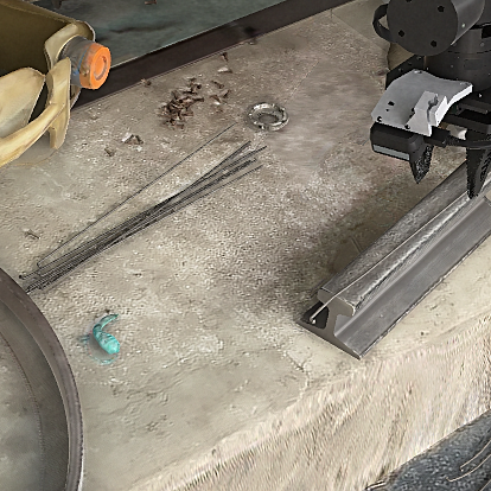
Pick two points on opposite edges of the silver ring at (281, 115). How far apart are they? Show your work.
Real size ≈ 3.9 cm
Edges: (246, 114), (287, 119)
Apparent size = √((287 − 246)² + (119 − 114)²) = 41 px
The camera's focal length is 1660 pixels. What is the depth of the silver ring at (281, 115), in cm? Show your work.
Depth = focal length × real size / apparent size = 1660 × 3.9 / 41 = 157.9 cm
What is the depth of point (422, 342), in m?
1.37
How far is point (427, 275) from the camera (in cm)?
142.0
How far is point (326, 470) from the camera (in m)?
1.36
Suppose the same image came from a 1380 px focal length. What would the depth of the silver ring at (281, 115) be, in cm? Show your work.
Depth = focal length × real size / apparent size = 1380 × 3.9 / 41 = 131.3 cm
